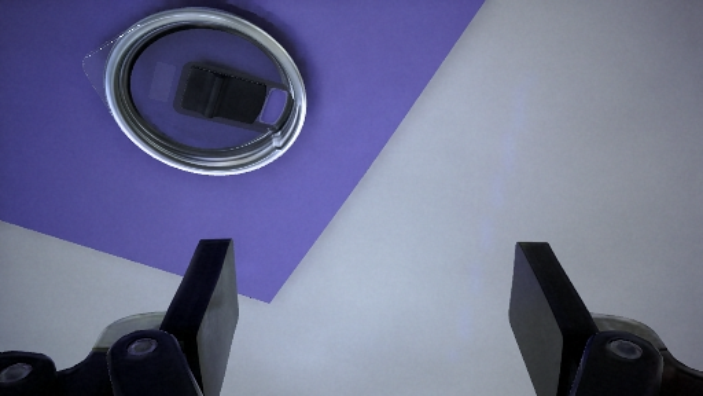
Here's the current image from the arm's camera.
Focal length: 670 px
For alignment with point <321, 182>, the direction of travel is left.
For alignment with point <315, 205>, the direction of travel is left.
Distance from the claw tips to point <363, 381> is estimated at thirty-three centimetres.
The along-axis distance from the fingertips to point <315, 205> works out to eighteen centimetres.
Moving straight along its axis, the tool tip reaches the level of point <321, 182> after seventeen centimetres.
